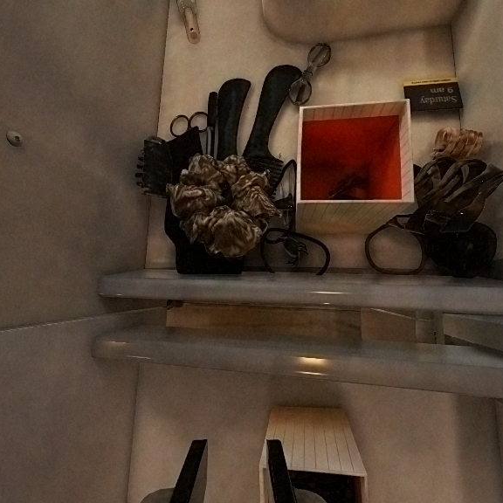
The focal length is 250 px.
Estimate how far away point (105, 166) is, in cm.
21.9
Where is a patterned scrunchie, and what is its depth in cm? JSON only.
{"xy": [232, 223], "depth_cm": 19.2}
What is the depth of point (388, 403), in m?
0.21
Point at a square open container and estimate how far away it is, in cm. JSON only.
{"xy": [378, 135], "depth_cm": 20.0}
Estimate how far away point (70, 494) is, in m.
0.18
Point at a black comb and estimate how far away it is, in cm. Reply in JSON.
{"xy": [233, 96], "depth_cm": 28.2}
